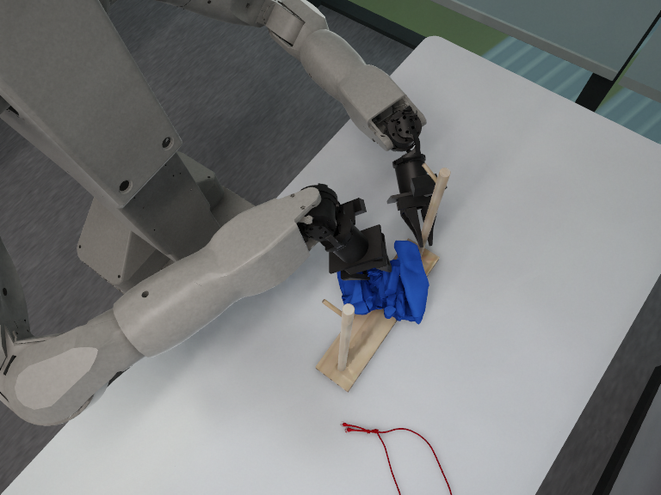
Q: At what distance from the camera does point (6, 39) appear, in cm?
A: 57.9
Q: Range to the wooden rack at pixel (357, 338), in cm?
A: 91.3
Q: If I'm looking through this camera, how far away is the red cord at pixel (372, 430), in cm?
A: 85.4
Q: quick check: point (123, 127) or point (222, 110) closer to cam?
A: point (123, 127)
